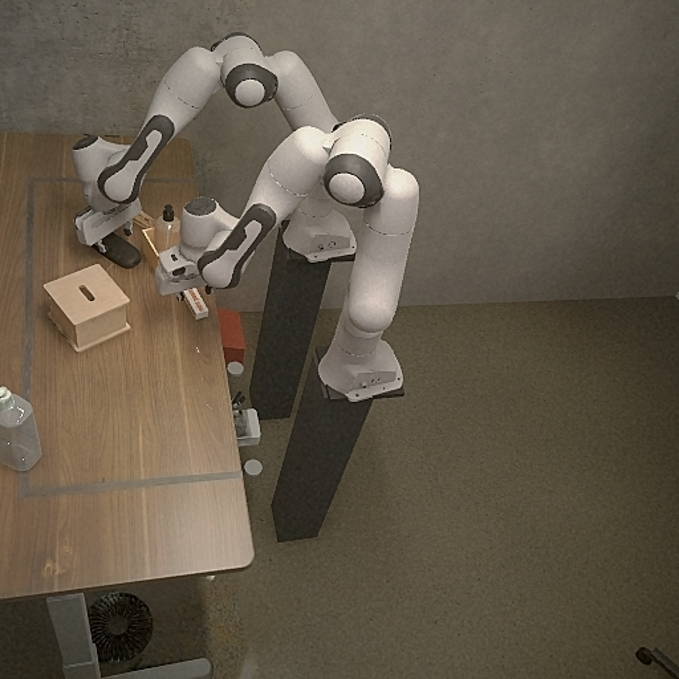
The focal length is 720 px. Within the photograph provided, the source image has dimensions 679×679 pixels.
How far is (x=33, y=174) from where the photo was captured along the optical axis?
7.028 ft

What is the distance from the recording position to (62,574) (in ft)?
4.687

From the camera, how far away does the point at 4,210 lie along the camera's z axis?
6.646 feet

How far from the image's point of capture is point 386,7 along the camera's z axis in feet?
7.304

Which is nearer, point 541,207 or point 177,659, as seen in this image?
point 177,659

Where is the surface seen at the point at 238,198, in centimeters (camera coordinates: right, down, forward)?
(-37.3, -52.0, 265.4)

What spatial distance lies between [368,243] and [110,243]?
0.837 metres

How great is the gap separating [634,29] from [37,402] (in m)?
2.262

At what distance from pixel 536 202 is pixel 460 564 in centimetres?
150.5

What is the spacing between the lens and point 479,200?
294.8 cm

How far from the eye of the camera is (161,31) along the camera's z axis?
2.122 meters

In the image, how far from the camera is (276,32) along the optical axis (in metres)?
2.206

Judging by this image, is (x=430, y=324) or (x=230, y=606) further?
(x=430, y=324)

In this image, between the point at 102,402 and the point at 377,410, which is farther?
the point at 377,410

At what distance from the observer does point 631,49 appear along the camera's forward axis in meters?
2.556

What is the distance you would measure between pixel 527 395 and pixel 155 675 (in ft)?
6.100

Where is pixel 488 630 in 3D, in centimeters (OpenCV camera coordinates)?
(50.4, 98.4, 243.9)

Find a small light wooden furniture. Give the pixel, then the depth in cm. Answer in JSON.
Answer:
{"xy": [86, 307], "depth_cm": 172.5}
